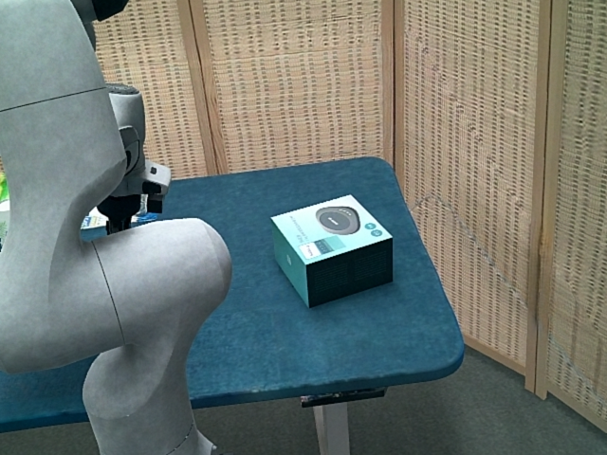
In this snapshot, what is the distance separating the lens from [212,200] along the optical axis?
1558mm

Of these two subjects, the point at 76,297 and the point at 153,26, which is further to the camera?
the point at 153,26

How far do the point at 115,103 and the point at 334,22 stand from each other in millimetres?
881

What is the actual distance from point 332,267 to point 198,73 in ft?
2.87

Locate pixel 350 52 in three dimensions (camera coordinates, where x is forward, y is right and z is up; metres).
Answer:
(1.860, 0.122, 0.456)

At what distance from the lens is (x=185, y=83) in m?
1.88

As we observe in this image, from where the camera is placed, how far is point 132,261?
0.68 metres

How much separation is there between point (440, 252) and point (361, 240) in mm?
869

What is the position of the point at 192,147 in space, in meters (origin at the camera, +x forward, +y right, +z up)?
(1.969, -0.308, 0.221)

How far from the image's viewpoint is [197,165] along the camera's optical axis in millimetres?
1998

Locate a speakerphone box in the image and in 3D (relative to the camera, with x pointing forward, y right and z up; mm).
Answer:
[325,271], at (1193, 37, -74)

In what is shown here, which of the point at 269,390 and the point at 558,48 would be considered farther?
the point at 558,48

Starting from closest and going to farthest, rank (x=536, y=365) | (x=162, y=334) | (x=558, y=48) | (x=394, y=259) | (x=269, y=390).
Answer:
(x=162, y=334)
(x=269, y=390)
(x=394, y=259)
(x=558, y=48)
(x=536, y=365)

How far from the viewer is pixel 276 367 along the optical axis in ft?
3.63

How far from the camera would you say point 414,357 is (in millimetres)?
1100

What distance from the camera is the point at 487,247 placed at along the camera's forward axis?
187.3 centimetres

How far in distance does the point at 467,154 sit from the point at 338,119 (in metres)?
0.38

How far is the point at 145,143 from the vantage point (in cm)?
195.1
